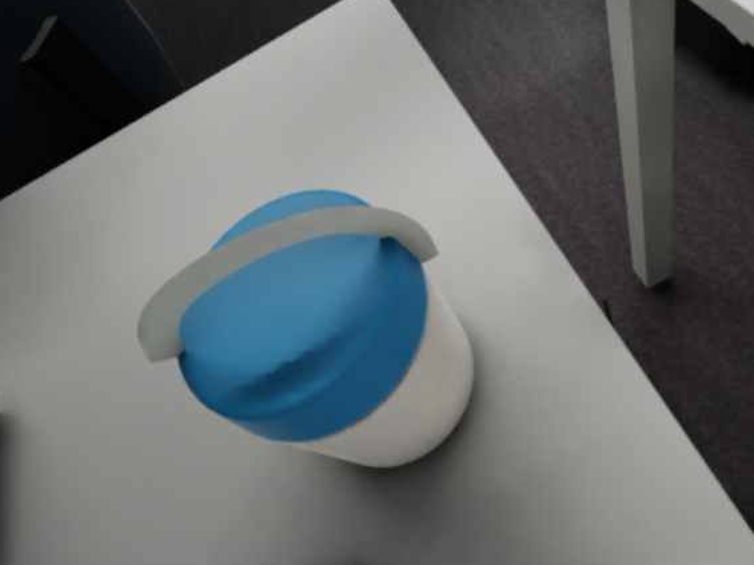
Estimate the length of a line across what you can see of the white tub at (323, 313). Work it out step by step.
Physical size: about 9.7 cm
Edges: (273, 440), (362, 200)
Apparent size = sqrt((362 - 273)^2 + (440 - 200)^2) = 256 px
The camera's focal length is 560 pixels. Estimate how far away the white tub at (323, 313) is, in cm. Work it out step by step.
Depth = focal length * physical size / apparent size = 560 * 9.7 / 256 = 21.2 cm
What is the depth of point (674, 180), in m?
1.17
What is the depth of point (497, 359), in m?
0.30
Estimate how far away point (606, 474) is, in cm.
25.7
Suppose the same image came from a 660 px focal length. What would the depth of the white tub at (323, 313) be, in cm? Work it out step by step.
Depth = focal length * physical size / apparent size = 660 * 9.7 / 256 = 25.0 cm
